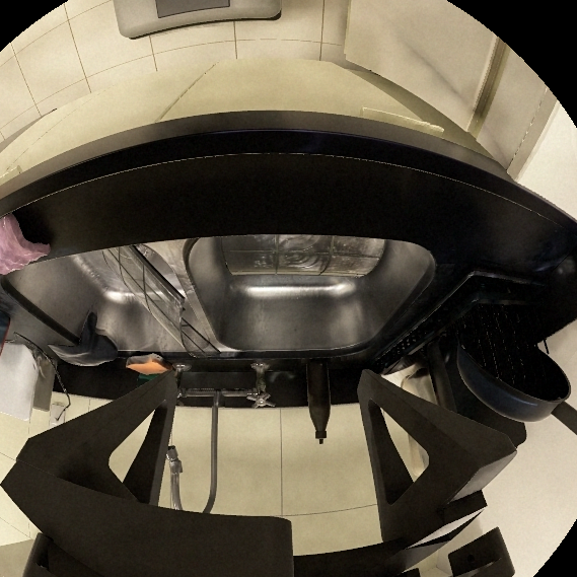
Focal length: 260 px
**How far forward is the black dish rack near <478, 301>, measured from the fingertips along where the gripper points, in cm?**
Roughly 15.6 centimeters ahead of the tips.

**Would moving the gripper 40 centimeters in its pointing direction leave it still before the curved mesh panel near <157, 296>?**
no

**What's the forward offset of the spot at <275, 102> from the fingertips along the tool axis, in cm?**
About 23.6 centimeters.

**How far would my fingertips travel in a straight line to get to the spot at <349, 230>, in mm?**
187 millimeters, roughly.

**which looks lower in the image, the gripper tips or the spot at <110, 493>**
In the image, the spot at <110, 493> appears lower than the gripper tips.

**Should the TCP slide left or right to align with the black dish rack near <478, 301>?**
Should be right.

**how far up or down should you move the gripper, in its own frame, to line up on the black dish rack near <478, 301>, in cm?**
The gripper's vertical error to the black dish rack near <478, 301>, expressed in its own frame, is 1.9 centimeters down.

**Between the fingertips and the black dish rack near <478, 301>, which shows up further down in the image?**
The fingertips are further down in the image.

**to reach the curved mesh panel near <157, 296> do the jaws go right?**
no

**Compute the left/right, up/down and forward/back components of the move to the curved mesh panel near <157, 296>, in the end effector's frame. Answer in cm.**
Go 15.4 centimeters to the left, 5.7 centimeters down and 23.6 centimeters forward.

